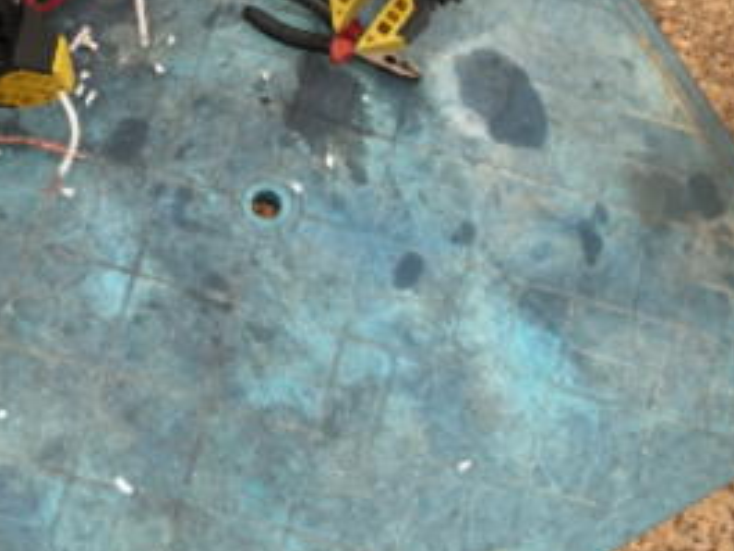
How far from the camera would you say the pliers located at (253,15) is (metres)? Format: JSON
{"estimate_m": 1.58}
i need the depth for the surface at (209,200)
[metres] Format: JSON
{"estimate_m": 1.54}
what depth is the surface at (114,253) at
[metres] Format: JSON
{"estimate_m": 1.51}
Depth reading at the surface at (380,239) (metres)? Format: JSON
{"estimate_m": 1.55}
